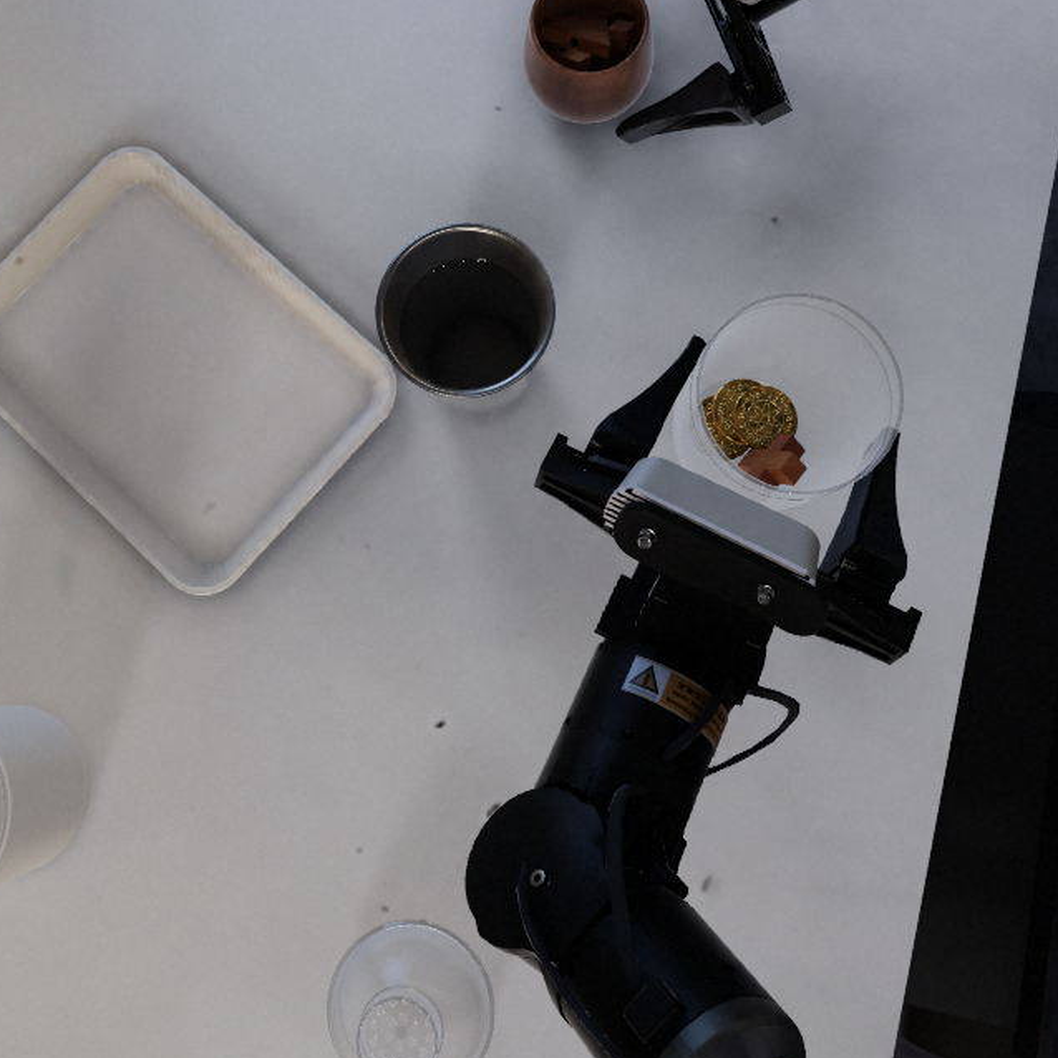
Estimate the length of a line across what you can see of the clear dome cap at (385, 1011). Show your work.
Actual span ≈ 8.5 cm
Opposite edges: (326, 1011), (494, 1011)
Apparent span = 494 − 326 = 168 px
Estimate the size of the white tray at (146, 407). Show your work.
Actual span ≈ 23.8 cm
Opposite edges: (31, 231), (309, 500)
Apparent span = √((309 − 31)² + (500 − 231)²) = 387 px
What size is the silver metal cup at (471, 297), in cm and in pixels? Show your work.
Actual span ≈ 9.0 cm
Opposite edges: (422, 388), (508, 232)
Apparent span = √((508 − 422)² + (388 − 232)²) = 178 px
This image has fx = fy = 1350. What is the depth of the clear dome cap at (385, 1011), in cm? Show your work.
Depth = focal length × actual span / apparent span = 1350 × 8.5 / 168 = 68.3 cm
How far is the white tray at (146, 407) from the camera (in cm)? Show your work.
Depth = focal length × actual span / apparent span = 1350 × 23.8 / 387 = 83.0 cm
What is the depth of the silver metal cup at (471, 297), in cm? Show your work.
Depth = focal length × actual span / apparent span = 1350 × 9.0 / 178 = 68.3 cm
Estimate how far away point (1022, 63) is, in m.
0.810
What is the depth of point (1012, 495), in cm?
129.2
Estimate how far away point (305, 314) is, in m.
0.801
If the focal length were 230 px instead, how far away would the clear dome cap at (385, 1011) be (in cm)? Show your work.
Depth = focal length × actual span / apparent span = 230 × 8.5 / 168 = 11.6 cm
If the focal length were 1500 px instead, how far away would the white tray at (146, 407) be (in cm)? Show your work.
Depth = focal length × actual span / apparent span = 1500 × 23.8 / 387 = 92.2 cm
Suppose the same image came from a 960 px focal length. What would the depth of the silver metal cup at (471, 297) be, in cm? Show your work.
Depth = focal length × actual span / apparent span = 960 × 9.0 / 178 = 48.5 cm
